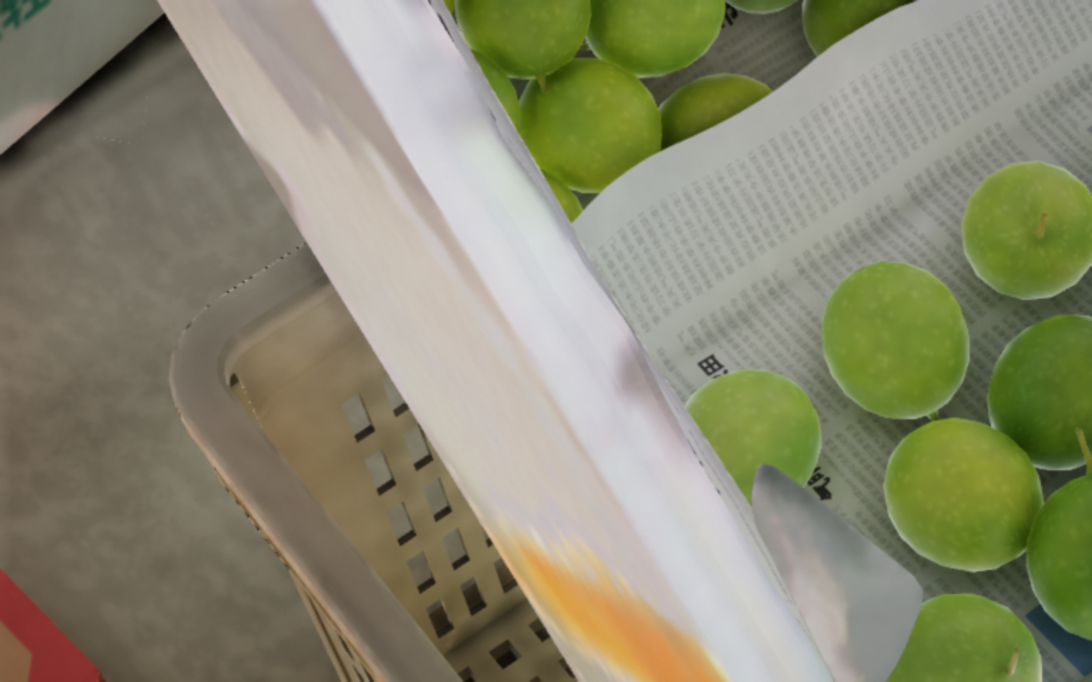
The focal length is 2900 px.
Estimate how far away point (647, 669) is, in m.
1.063
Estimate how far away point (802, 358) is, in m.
1.131
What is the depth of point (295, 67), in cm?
99.9
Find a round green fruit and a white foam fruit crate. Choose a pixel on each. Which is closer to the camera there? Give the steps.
Round green fruit: pixel (1052, 226), depth ≈ 109.0 cm
White foam fruit crate: pixel (560, 446), depth ≈ 96.9 cm
Depths: 96.9 < 109.0
Closer to the camera: white foam fruit crate
